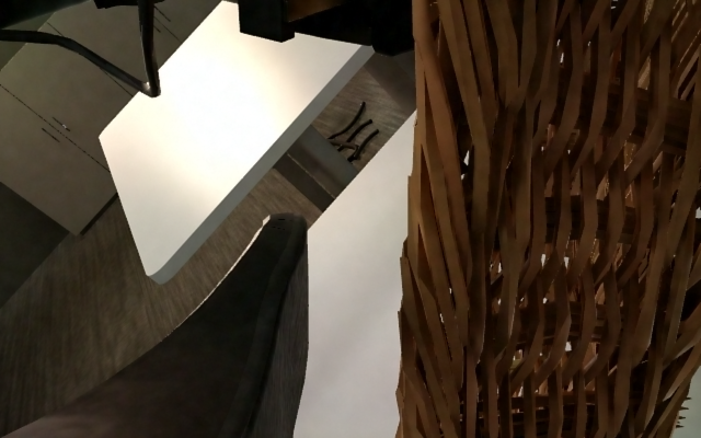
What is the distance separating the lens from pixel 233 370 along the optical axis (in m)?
0.07

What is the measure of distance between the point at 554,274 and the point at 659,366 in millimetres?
36

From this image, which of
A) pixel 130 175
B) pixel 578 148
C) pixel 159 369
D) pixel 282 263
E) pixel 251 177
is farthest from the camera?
pixel 130 175

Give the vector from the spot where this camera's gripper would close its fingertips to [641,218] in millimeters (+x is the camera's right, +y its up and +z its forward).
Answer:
(9, 7, 6)

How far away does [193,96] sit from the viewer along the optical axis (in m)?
1.76

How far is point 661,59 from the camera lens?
114 millimetres

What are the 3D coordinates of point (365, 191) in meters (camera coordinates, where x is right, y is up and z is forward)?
(0.017, 0.033, 0.836)

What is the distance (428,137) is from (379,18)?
0.562 ft

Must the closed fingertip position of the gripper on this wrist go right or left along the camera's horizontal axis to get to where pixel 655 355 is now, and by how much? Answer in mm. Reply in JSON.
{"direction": "right", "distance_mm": 19}

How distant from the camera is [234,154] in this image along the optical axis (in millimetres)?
1239

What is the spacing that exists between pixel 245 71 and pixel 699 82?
4.930ft

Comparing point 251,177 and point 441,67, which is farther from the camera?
point 251,177

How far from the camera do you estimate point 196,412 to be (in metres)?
0.07

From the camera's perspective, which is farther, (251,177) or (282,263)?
(251,177)

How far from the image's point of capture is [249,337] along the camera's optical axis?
0.263 feet

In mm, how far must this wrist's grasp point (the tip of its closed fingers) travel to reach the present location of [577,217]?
11

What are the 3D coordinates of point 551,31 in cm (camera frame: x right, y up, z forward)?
(2.9, 2.7, 10.3)

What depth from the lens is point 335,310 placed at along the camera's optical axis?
715mm

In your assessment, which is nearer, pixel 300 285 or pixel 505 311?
pixel 300 285

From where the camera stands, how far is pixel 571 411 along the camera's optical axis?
159 mm

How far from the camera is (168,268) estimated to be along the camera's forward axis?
3.715ft

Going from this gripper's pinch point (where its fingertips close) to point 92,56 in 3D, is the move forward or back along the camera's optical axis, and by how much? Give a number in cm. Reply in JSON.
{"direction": "forward", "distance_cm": 21.1}

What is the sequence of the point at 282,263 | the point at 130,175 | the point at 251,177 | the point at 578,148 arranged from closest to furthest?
the point at 282,263 → the point at 578,148 → the point at 251,177 → the point at 130,175

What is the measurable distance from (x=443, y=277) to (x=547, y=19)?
0.04m

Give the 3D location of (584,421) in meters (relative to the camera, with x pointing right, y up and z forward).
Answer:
(0.051, -0.044, 0.155)

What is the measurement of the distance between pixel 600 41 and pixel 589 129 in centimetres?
1.4
